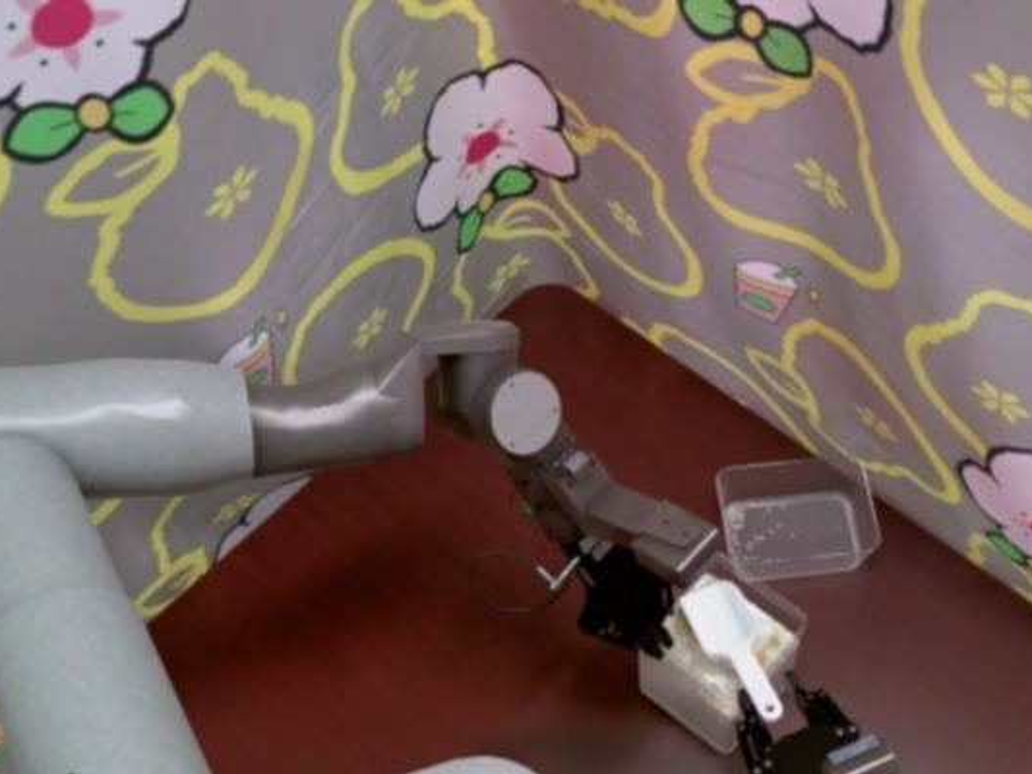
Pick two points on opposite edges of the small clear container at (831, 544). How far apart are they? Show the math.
Actual size: about 14.2 cm
Edge pixels: (724, 526), (873, 510)
Size in the image = sqrt((873 - 724)^2 + (526 - 510)^2) = 150 px
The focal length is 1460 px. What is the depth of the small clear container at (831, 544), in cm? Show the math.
Distance = focal length * actual size / size in the image = 1460 * 14.2 / 150 = 138.2 cm
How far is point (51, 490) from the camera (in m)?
0.86
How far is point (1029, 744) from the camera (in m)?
1.29
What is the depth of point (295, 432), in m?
0.96
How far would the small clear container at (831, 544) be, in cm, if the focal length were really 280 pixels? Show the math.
Distance = focal length * actual size / size in the image = 280 * 14.2 / 150 = 26.5 cm
